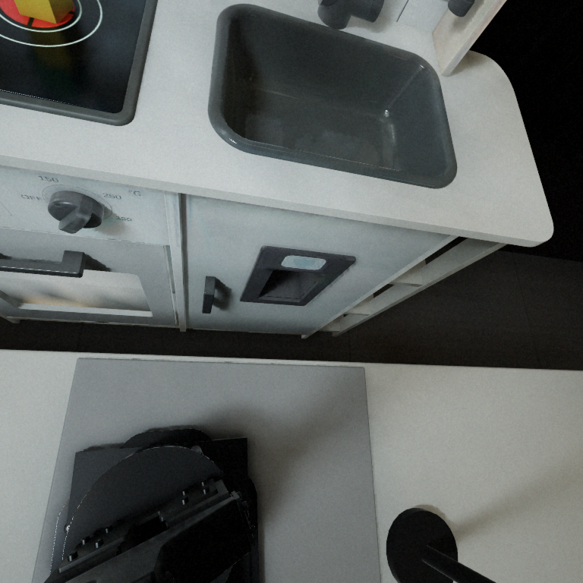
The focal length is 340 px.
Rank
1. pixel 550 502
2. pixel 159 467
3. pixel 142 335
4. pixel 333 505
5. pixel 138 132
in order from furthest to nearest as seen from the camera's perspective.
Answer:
pixel 142 335
pixel 550 502
pixel 333 505
pixel 138 132
pixel 159 467

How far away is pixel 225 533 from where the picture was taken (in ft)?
0.541

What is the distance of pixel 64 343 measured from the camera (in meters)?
0.693

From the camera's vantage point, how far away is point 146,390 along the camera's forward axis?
12.18 inches

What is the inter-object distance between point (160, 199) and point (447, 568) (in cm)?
39.2

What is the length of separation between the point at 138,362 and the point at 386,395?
25.7 cm

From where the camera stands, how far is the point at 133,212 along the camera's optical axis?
31.1 cm

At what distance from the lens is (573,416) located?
435 millimetres

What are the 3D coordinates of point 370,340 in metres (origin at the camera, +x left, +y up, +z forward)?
(-0.201, -0.125, 0.880)

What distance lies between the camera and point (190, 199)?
290 millimetres

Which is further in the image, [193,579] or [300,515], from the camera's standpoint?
[300,515]

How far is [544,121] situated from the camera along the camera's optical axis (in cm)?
136.6

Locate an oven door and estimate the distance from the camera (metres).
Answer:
[113,265], 0.420 metres

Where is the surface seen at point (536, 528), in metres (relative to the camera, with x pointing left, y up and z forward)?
(-0.265, -0.257, 0.372)

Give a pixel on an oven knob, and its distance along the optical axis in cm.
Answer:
(88, 209), 28.4 cm

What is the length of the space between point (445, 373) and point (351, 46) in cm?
37.9

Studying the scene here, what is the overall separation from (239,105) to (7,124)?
8.22 inches

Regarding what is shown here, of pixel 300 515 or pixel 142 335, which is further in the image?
pixel 142 335

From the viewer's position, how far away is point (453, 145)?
0.357 meters
